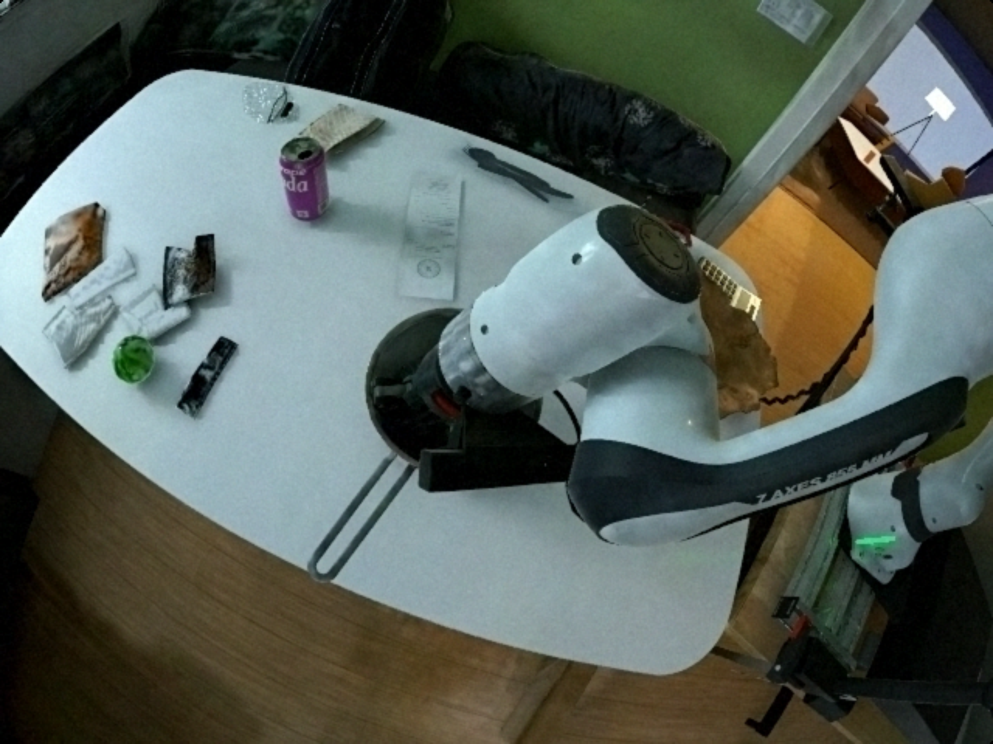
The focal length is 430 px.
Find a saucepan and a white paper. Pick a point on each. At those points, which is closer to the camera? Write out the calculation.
Saucepan: pixel (415, 341), depth ≈ 46.8 cm
White paper: pixel (421, 270), depth ≈ 57.6 cm
Compare the depths: 46.8 < 57.6
Closer to the camera: saucepan
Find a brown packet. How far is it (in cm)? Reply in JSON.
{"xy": [67, 258], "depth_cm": 42.9}
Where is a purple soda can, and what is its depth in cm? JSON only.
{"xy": [307, 191], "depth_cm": 51.1}
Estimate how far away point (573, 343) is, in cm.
23.2
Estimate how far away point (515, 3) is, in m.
0.878
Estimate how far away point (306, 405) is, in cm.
47.4
